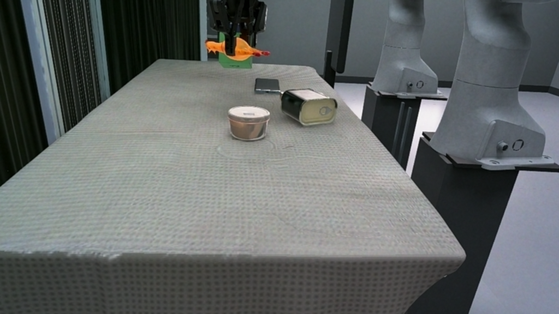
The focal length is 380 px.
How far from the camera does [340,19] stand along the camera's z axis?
2.129 meters

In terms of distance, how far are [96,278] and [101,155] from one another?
0.270 m

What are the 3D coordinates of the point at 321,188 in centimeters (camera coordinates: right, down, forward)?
(6.3, 4.8, 57.1)

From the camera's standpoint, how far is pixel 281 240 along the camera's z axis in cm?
44.5

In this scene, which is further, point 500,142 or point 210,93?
point 210,93

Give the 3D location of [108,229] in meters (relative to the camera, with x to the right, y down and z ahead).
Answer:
(-0.200, 0.085, 0.442)

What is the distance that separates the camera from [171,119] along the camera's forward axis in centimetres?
82.0

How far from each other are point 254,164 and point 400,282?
0.969ft

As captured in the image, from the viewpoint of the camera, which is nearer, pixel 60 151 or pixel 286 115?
pixel 60 151

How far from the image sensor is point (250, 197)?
0.533 m

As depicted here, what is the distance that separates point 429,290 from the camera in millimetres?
822

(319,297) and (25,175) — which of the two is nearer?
(319,297)

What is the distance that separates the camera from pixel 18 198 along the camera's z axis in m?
0.490

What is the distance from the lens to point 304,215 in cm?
50.0

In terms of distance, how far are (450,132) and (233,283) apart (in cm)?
51.6

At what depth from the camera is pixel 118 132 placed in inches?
28.52

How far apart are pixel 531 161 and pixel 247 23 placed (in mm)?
598
